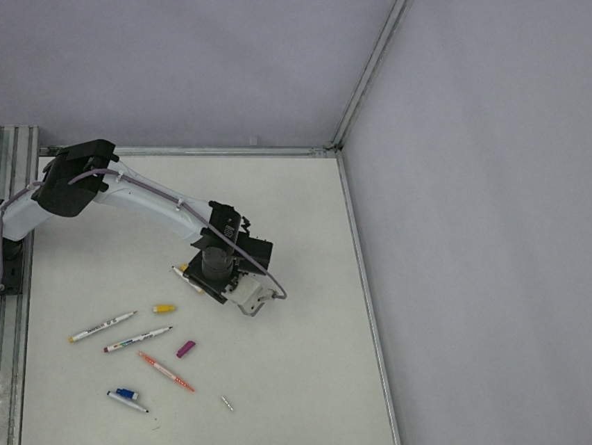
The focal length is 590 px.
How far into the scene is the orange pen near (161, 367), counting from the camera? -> ~1.172 metres
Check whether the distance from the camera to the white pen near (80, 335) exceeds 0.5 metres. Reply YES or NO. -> YES
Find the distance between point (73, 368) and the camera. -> ~1.146 metres
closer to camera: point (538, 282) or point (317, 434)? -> point (538, 282)
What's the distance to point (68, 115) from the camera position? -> ~1.361 metres
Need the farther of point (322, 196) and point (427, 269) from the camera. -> point (322, 196)
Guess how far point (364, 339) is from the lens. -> ~1.299 metres
